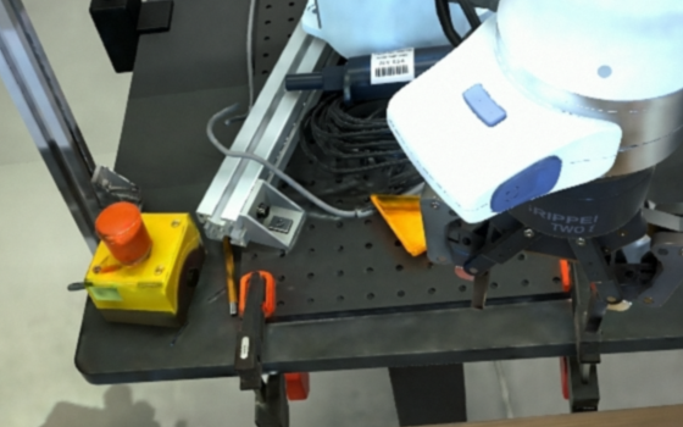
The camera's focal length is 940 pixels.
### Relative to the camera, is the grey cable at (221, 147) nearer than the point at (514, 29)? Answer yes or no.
no

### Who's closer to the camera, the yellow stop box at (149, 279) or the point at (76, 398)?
The yellow stop box at (149, 279) is nearer the lens.

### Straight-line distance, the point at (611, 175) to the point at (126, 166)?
It comes to 632 mm.

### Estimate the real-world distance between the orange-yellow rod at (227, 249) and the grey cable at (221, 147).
I'd say 92 mm.

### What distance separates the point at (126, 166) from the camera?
Estimated at 926 mm.

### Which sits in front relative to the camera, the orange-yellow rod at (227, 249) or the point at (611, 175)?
The point at (611, 175) is closest.

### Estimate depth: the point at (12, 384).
Approximately 1628 mm.

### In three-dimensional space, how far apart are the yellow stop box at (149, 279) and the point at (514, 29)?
The distance is about 475 mm.

